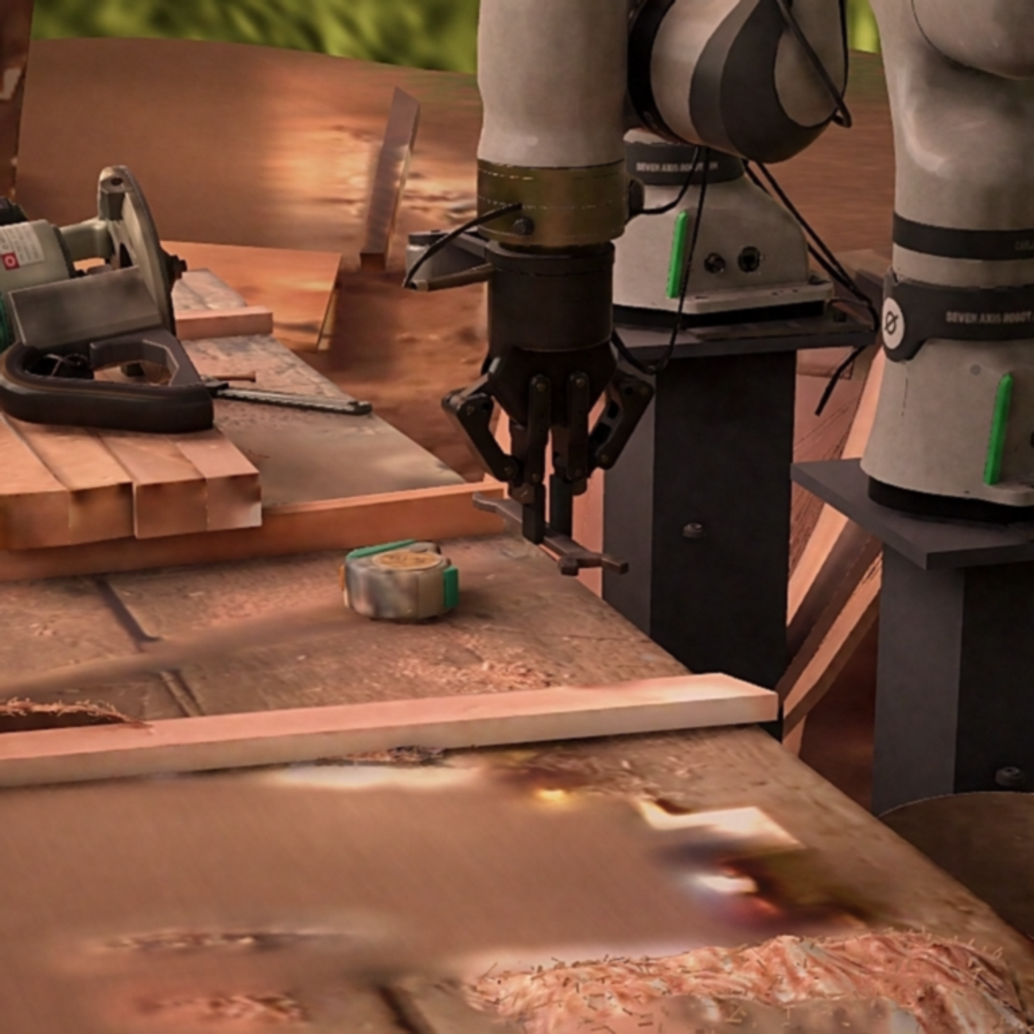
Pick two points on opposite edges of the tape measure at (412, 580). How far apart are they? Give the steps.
True size ≈ 7.6 cm
Edge pixels: (340, 580), (459, 580)
Size in the image = 459 - 340 = 119 px
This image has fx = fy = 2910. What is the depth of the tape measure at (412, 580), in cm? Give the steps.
Depth = focal length · true size / size in the image = 2910 · 7.6 / 119 = 185.8 cm
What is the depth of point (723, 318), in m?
2.526
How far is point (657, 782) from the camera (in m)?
1.540
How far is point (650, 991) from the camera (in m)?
1.252
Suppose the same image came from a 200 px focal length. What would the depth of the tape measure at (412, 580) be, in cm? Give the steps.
Depth = focal length · true size / size in the image = 200 · 7.6 / 119 = 12.8 cm
